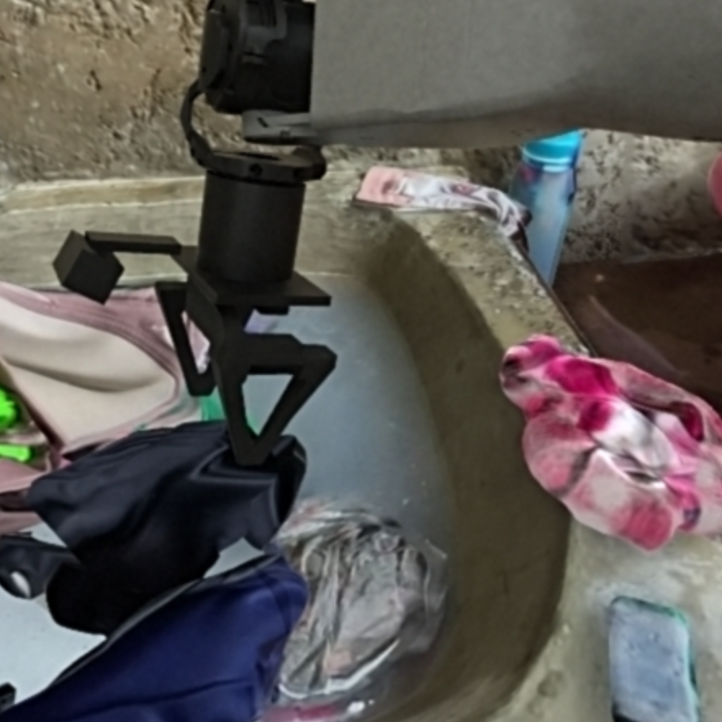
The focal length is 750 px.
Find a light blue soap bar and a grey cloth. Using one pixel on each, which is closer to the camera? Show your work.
Light blue soap bar: at (650, 693), depth ≈ 30.7 cm
Grey cloth: at (362, 577), depth ≈ 41.5 cm
Depths: 30.7 < 41.5
Closer: light blue soap bar
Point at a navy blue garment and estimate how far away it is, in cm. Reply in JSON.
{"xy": [182, 642], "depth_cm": 34.8}
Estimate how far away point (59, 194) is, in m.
0.651
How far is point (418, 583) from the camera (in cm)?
41.1
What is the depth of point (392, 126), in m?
0.340
